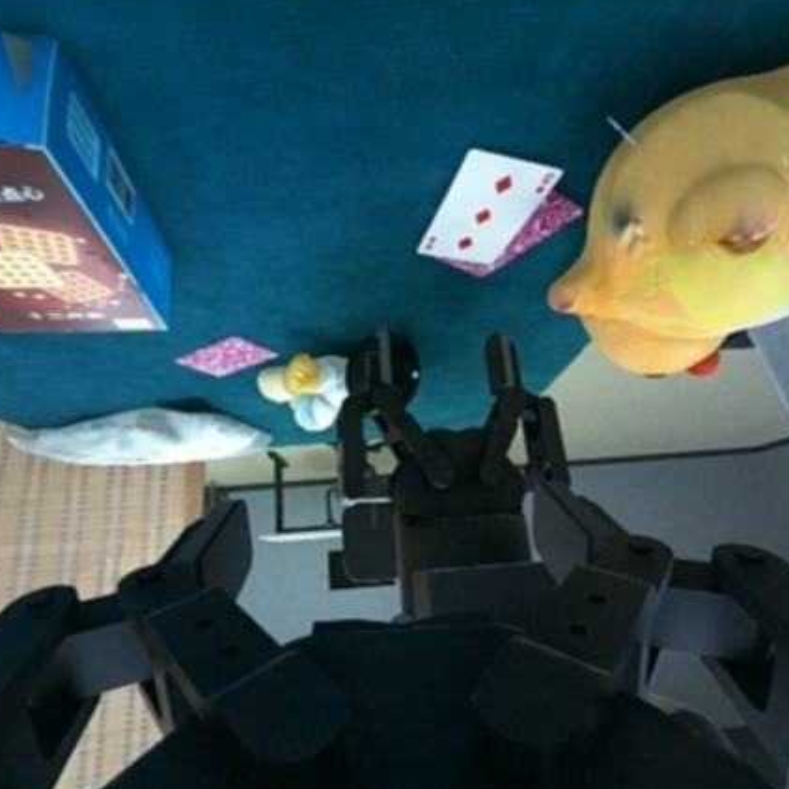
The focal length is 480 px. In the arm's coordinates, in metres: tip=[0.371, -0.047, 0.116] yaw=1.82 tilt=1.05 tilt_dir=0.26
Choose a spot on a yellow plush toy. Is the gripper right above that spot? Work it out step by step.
Yellow plush toy: pixel (692, 209)
Where the gripper would land: (355, 50)
Error right in the image ≈ 0.117 m
Error up in the image ≈ 0.004 m
Image right, in the arm's axes = (cos(yaw), sin(yaw)) = (cos(1.82), sin(1.82)) = (-0.247, 0.969)
Image up, in the arm's axes = (-sin(yaw), cos(yaw)) = (-0.969, -0.247)
Move = error right * image right + error up * image up = 0.117 * (-0.247, 0.969) + 0.004 * (-0.969, -0.247) = (-0.033, 0.112) m
Goal = tip + move = (0.371, -0.047) + (-0.033, 0.112) = (0.338, 0.065) m
Distance to move = sqrt((-0.033)^2 + 0.112^2) = 0.117 m
Lined up (within 0.02 m)? 0.117 >= 0.02, so no
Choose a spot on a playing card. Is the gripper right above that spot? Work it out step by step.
Playing card: pixel (467, 234)
Where the gripper would land: (355, 50)
Error right in the image ≈ 0.064 m
Error up in the image ≈ -0.118 m
Image right, in the arm's axes = (cos(yaw), sin(yaw)) = (cos(1.82), sin(1.82)) = (-0.247, 0.969)
Image up, in the arm's axes = (-sin(yaw), cos(yaw)) = (-0.969, -0.247)
Move = error right * image right + error up * image up = 0.064 * (-0.247, 0.969) + (-0.118) * (-0.969, -0.247) = (0.099, 0.091) m
Goal = tip + move = (0.371, -0.047) + (0.099, 0.091) = (0.470, 0.044) m
Distance to move = sqrt(0.099^2 + 0.091^2) = 0.134 m
Lined up (within 0.02 m)? 0.134 >= 0.02, so no
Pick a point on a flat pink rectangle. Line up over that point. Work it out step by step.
Flat pink rectangle: pixel (224, 364)
Where the gripper would land: (355, 50)
Error right in the image ≈ -0.155 m
Error up in the image ≈ -0.309 m
Image right, in the arm's axes = (cos(yaw), sin(yaw)) = (cos(1.82), sin(1.82)) = (-0.247, 0.969)
Image up, in the arm's axes = (-sin(yaw), cos(yaw)) = (-0.969, -0.247)
Move = error right * image right + error up * image up = -0.155 * (-0.247, 0.969) + (-0.309) * (-0.969, -0.247) = (0.338, -0.074) m
Goal = tip + move = (0.371, -0.047) + (0.338, -0.074) = (0.709, -0.121) m
Distance to move = sqrt(0.338^2 + (-0.074)^2) = 0.346 m
Lined up before moving (within 0.02 m)? 0.346 >= 0.02, so no
